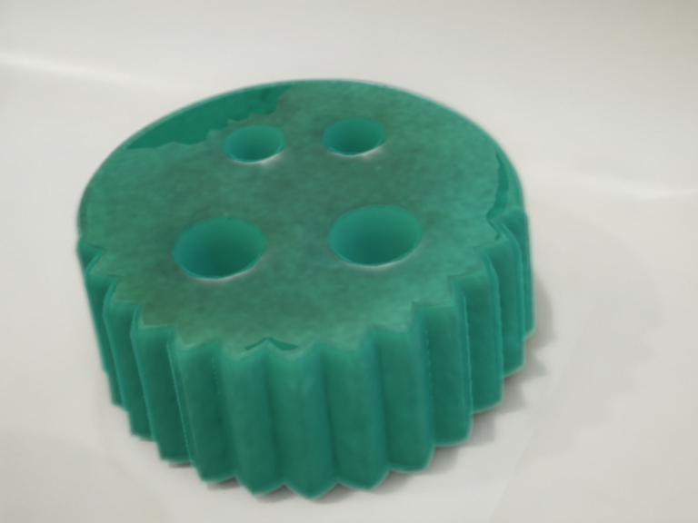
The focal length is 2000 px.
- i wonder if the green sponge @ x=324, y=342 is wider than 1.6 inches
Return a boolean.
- True
